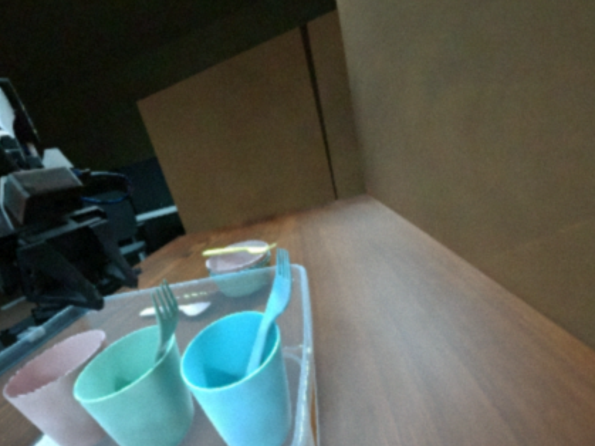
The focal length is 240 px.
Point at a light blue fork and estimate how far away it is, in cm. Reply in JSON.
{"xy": [280, 293], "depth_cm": 19.4}
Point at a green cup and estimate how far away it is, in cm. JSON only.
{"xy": [132, 388], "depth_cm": 16.6}
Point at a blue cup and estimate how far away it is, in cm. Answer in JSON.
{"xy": [213, 355], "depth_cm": 20.7}
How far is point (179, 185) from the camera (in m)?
1.015
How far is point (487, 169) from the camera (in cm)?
26.5
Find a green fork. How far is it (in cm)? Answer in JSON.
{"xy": [171, 317], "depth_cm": 17.0}
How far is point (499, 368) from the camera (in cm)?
19.6
